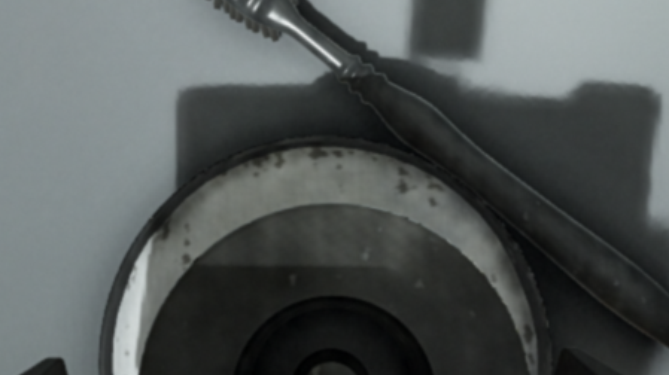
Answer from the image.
- Would you say the spot at (316, 338) or the dark grey toothbrush @ (604, 271) is farther from the camera?
- Looks like the dark grey toothbrush @ (604, 271).
- What distance separates the spot at (191, 87) from the camera? No need to be exact.
- About 20 cm.
- If you measured from the camera, would the spot at (359, 256) or the spot at (492, 37) be closer?
- the spot at (359, 256)
- the spot at (291, 88) further than 50 cm from cam
- no
- Looking at this photo, what's the depth of the spot at (633, 113)? No need to be exact.
- Roughly 20 cm.
- Give me the range from the camera to the spot at (334, 88). No need to be exact.
- Its depth is about 21 cm.
